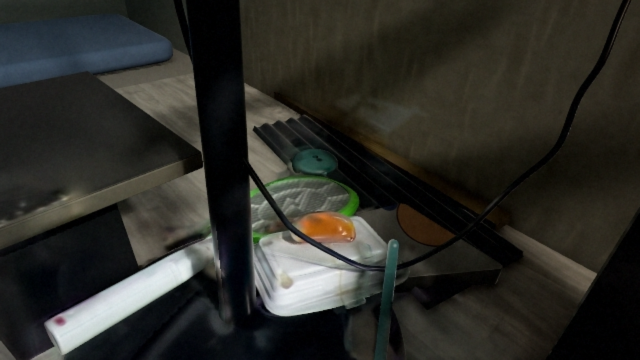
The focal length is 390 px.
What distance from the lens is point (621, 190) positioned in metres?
0.538

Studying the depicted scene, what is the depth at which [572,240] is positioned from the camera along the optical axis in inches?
24.15

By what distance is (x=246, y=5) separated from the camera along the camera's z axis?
1.072 meters

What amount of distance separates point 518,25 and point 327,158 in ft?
1.316

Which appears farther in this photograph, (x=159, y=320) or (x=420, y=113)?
(x=420, y=113)

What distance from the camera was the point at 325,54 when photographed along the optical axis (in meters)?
0.898

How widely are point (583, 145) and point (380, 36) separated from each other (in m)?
0.402

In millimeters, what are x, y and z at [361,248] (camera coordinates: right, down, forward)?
(51, 85, 484)

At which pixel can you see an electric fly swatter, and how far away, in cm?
(87,321), 40.4 cm

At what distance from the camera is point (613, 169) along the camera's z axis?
1.762 feet

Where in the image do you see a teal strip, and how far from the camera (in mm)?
(384, 329), 383 mm

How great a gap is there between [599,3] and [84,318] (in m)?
0.699

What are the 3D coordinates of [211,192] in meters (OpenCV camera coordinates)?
(-0.093, 0.011, 0.336)

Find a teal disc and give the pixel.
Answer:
[310,160]

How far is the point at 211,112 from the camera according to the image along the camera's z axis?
0.958ft

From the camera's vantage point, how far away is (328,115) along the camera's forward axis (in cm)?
96.6

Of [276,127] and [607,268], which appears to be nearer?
[607,268]

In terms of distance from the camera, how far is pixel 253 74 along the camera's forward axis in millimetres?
1168

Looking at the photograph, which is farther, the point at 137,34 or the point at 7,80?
the point at 137,34

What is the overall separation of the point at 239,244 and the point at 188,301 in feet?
0.485
